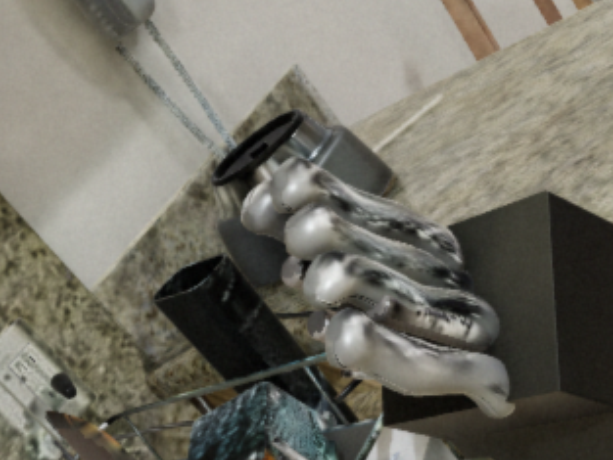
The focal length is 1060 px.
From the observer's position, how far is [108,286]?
1.121 m

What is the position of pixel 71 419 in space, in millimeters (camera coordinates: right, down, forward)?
(-129, 104, 575)

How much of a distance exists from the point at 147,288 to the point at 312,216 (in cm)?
65.9

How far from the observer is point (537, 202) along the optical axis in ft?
1.920

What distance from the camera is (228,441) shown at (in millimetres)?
769

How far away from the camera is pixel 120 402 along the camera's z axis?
1.089 meters

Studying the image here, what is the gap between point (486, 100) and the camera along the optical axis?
1129 millimetres

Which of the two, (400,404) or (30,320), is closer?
(400,404)

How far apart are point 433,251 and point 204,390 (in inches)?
15.40

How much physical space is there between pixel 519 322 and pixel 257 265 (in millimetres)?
535

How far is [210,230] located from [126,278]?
0.459ft

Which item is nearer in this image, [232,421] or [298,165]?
[298,165]

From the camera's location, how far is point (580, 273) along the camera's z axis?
1.910 feet

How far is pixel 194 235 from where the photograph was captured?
1.221 meters

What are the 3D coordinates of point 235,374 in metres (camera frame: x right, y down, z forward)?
(-0.062, 0.127, 0.918)

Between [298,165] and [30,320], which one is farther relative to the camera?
[30,320]

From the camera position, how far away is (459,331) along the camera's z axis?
56.2cm
